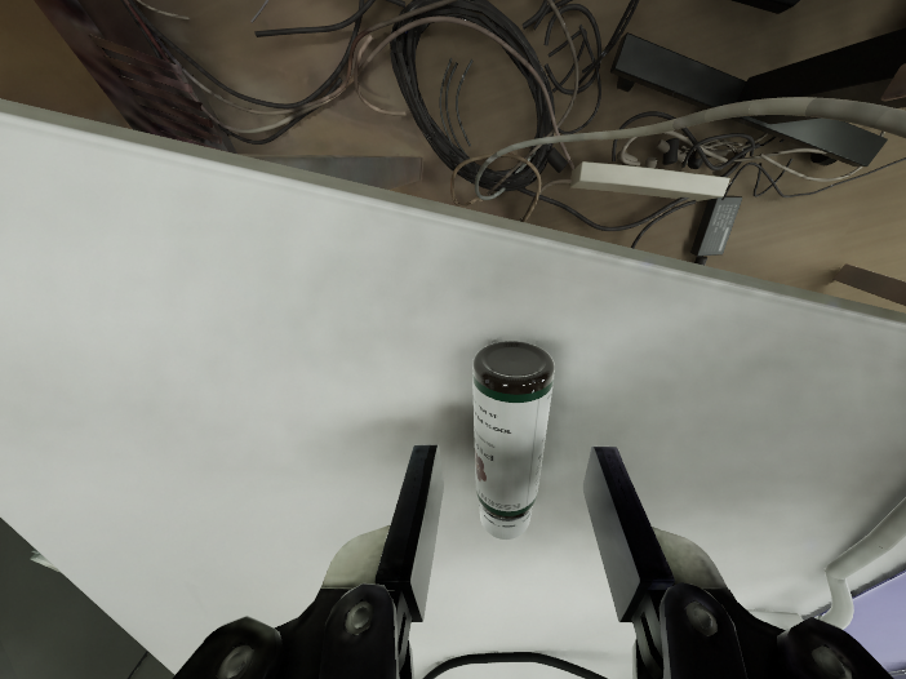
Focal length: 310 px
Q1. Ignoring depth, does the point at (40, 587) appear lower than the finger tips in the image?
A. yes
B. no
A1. A

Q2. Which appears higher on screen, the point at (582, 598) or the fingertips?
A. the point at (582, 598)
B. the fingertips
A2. B

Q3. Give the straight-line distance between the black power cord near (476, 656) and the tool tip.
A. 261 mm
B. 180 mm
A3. A

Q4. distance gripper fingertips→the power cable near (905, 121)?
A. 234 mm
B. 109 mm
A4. A

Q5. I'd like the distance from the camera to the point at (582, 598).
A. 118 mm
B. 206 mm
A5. B

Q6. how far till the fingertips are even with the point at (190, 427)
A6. 19 mm

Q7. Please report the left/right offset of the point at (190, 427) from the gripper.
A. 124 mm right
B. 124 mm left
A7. B

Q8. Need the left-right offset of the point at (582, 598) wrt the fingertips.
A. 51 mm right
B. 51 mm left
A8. A

